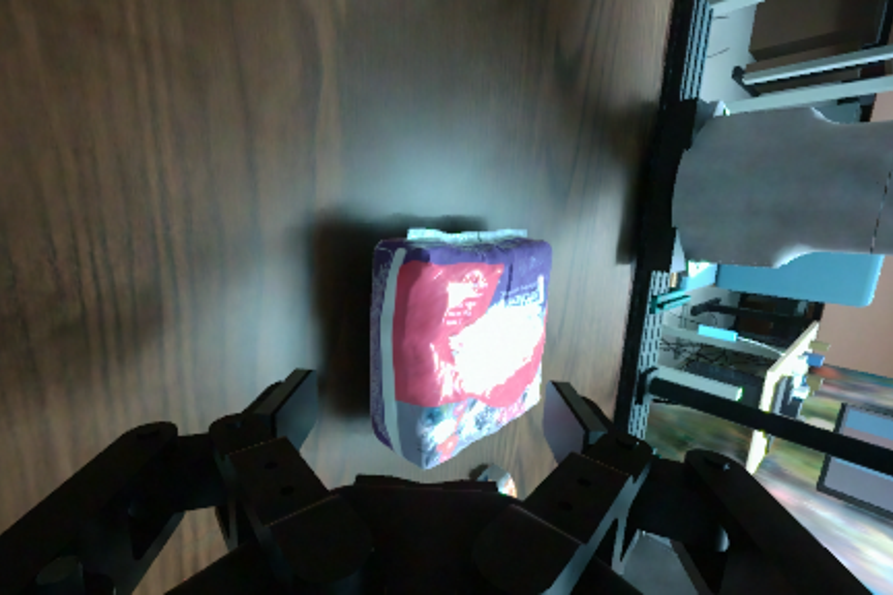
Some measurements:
Compared with the jaws, is the point at (x=848, y=129) on the left or the right? The point at (x=848, y=129)? right.
Compared with the jaws, is the point at (x=174, y=385) on the left or the right? The point at (x=174, y=385)? left.
Compared with the jaws, is the point at (x=242, y=116) on the left or the right? The point at (x=242, y=116)? left.
Determine the vertical component, in the gripper camera image, of the point at (x=848, y=129)'s offset from the gripper's pointing line. Nudge it 13.9 centimetres up.
